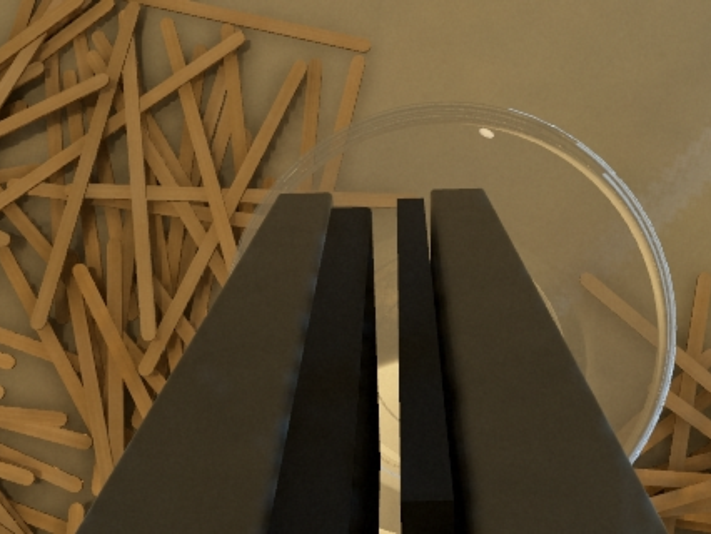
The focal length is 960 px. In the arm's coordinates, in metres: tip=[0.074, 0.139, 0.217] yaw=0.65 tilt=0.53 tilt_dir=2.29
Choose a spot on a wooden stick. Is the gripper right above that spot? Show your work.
Wooden stick: pixel (119, 344)
Where the gripper would land: (435, 401)
Offset right in the image: about -0.119 m
Offset up in the image: about 0.024 m
Image right, in the arm's axes = (cos(yaw), sin(yaw)) = (cos(0.65), sin(0.65)) = (0.796, 0.605)
Image up, in the arm's axes = (-sin(yaw), cos(yaw)) = (-0.605, 0.796)
Move = offset right * image right + offset up * image up = -0.119 * (0.796, 0.605) + 0.024 * (-0.605, 0.796) = (-0.109, -0.053) m
Goal = tip + move = (0.074, 0.139) + (-0.109, -0.053) = (-0.035, 0.086) m
Distance to move = sqrt((-0.109)^2 + (-0.053)^2) = 0.121 m
Lined up (within 0.02 m)? 0.121 >= 0.02, so no
